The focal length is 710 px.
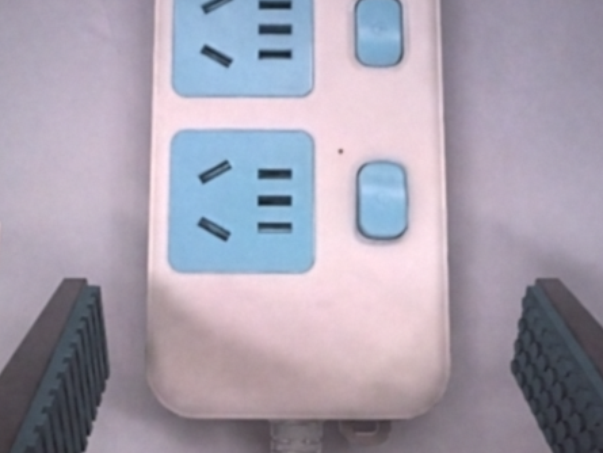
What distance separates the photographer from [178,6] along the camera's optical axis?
17.0cm

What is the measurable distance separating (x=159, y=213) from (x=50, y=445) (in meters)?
0.067

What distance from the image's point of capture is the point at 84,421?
5.11 inches

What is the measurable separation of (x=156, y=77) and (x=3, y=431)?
0.094 metres

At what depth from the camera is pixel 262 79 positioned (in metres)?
0.169

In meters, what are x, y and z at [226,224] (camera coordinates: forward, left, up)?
(0.164, 0.017, 0.000)

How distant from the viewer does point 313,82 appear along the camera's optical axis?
0.557 feet

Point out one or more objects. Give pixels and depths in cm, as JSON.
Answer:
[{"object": "white power strip", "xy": [316, 147], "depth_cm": 16.8}]

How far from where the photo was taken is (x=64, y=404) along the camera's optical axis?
11.6 centimetres

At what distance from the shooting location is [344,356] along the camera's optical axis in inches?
6.36

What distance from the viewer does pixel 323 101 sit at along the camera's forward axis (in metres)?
0.169

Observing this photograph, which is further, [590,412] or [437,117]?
[437,117]

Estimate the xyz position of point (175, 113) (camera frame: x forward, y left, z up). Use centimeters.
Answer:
(16.7, 3.0, 2.7)

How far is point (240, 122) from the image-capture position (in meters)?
0.168

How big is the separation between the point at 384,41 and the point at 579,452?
0.099 meters

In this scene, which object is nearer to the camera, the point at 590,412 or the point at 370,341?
the point at 590,412

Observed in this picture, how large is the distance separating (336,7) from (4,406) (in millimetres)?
117
